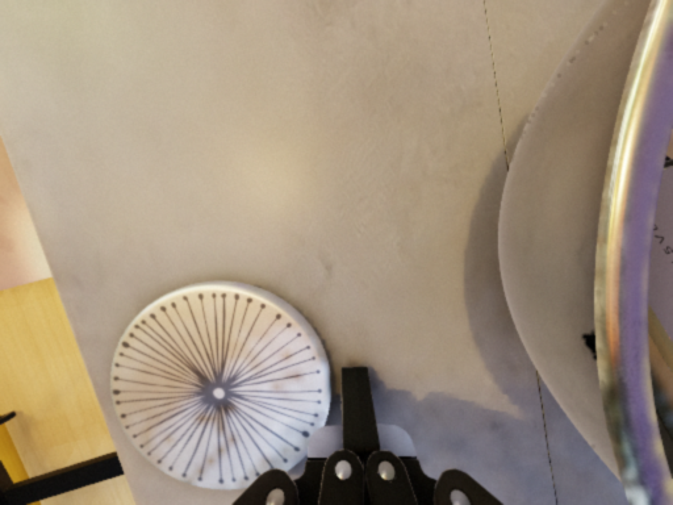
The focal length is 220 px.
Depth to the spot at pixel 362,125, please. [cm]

The depth is 9.9 cm.

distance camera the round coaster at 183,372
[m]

It's roughly 0.102 m from the lens.

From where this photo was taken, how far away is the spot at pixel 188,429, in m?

Depth: 0.105 m.

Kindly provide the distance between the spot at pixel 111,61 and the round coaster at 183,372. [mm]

About 142 mm, straight-line.

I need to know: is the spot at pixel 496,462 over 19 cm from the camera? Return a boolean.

false

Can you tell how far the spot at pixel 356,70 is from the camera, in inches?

Roughly 3.8 in.

